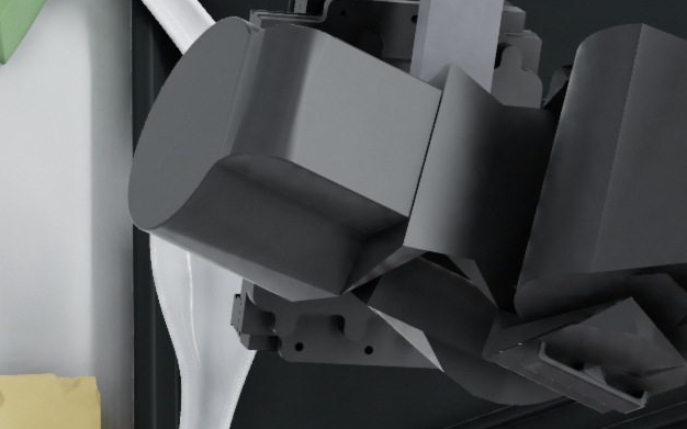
Seen from the camera, the spot at pixel [238, 12] lies at a depth of 1375 millimetres.
From where the picture was taken, the spot at pixel [600, 329] is about 1021 millimetres away.
Of the pair the spot at pixel [563, 63] and the spot at pixel [359, 248], the one farther out is the spot at pixel [563, 63].
